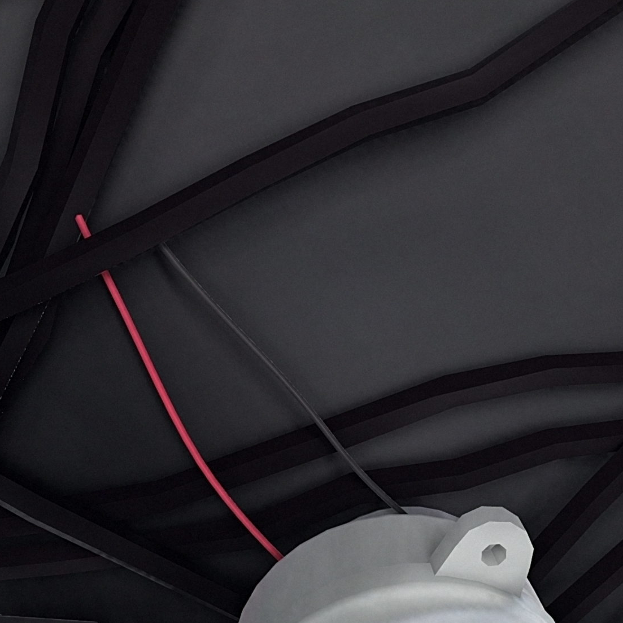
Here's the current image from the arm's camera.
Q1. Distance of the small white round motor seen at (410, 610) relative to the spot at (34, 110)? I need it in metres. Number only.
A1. 0.056

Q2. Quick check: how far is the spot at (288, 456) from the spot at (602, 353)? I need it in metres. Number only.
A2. 0.038

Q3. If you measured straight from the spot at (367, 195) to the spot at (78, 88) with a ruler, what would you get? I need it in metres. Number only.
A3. 0.032

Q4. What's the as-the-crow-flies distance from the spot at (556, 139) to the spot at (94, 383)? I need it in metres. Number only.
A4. 0.058

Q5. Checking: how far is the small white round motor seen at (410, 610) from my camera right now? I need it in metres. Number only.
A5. 0.075

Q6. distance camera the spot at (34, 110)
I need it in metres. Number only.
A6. 0.078

